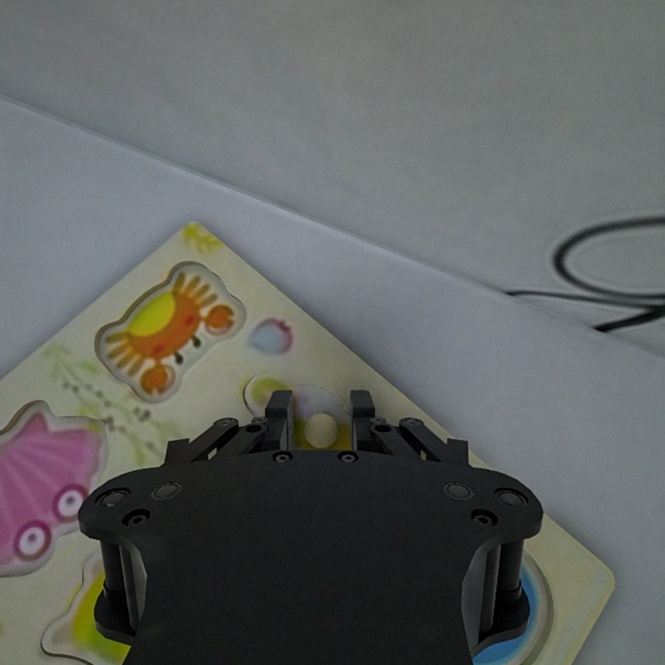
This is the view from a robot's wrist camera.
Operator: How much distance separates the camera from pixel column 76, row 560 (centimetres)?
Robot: The depth is 13.5 centimetres.
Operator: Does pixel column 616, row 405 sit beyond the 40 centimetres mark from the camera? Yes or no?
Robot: No
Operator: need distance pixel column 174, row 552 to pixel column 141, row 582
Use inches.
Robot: Close to 0.4 inches.
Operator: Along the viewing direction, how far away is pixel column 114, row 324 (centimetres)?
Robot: It's 16.5 centimetres away.
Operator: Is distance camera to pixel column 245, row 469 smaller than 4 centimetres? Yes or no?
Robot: No
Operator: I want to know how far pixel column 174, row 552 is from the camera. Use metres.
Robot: Pixel column 174, row 552 sits about 0.062 metres away.
